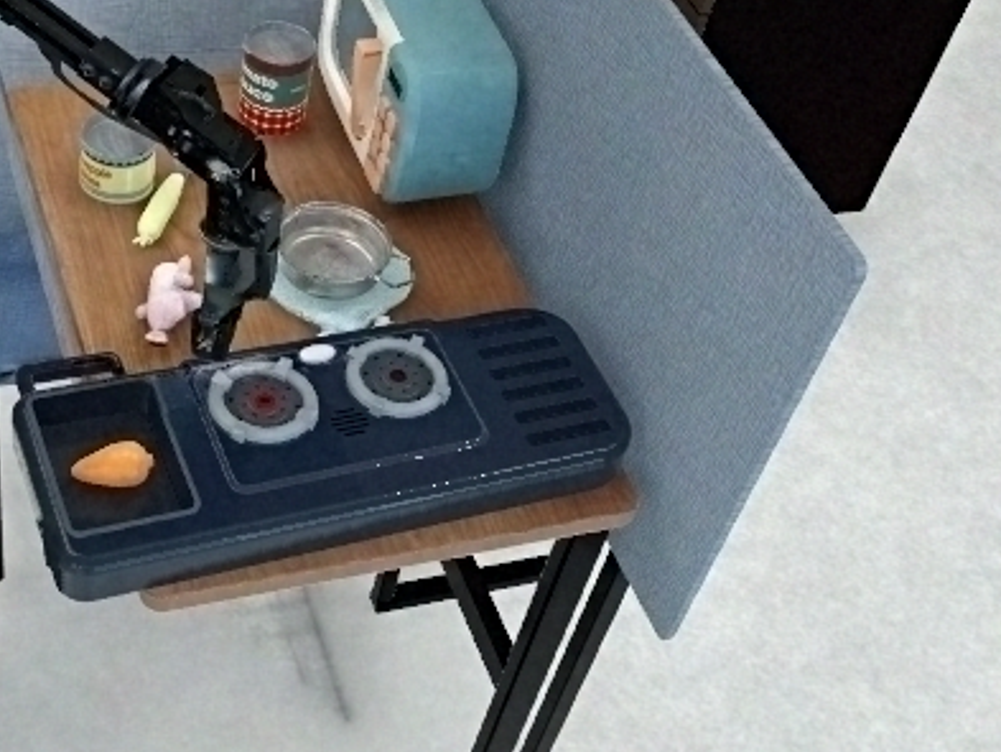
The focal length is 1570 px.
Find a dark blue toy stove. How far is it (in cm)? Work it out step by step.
Position in the image: (365, 444)
Opposite edges: (25, 490), (595, 363)
Span in the image = √((595 − 25)² + (490 − 363)²) = 584 px
Actual span ≈ 46.5 cm
Depth = focal length × actual span / span in the image = 1570 × 46.5 / 584 = 125.0 cm
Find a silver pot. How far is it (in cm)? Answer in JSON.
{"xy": [345, 245], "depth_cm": 137.4}
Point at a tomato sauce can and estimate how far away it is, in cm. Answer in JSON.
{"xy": [273, 57], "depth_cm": 142.3}
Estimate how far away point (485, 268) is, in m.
1.394
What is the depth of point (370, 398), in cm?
119.8
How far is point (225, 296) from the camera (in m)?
1.123
